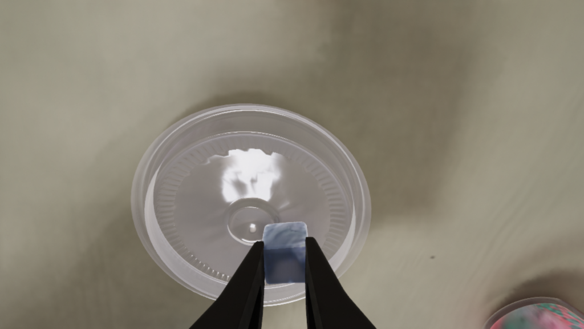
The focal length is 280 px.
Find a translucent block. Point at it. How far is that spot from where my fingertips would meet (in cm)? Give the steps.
Where the fingertips would meet: at (284, 251), depth ≈ 10.8 cm
Translucent block: at (291, 237), depth ≈ 10.9 cm
Forward = object depth − fingertip depth = 10.9 − 10.8 = 0.1 cm
Right of the fingertips ≈ 0.3 cm
Down from the fingertips ≈ -0.5 cm
Straight-line distance = √(forward² + right² + down²) = √(0.1² + 0.3² + (-0.5)²) = 0.6 cm
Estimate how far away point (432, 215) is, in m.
0.13
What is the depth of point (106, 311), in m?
0.16
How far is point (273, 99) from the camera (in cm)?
11.1
